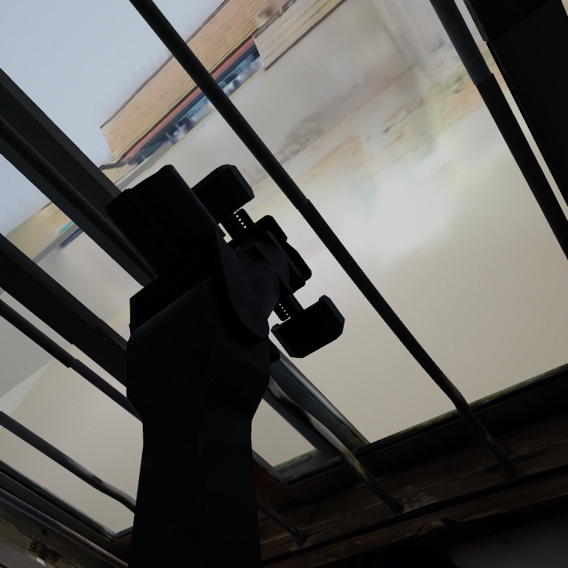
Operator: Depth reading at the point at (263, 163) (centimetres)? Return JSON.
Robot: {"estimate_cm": 36.3}
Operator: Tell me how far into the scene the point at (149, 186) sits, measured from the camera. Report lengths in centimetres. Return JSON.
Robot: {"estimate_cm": 28.4}
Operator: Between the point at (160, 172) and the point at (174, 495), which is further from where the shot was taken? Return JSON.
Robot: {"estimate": "point at (160, 172)"}
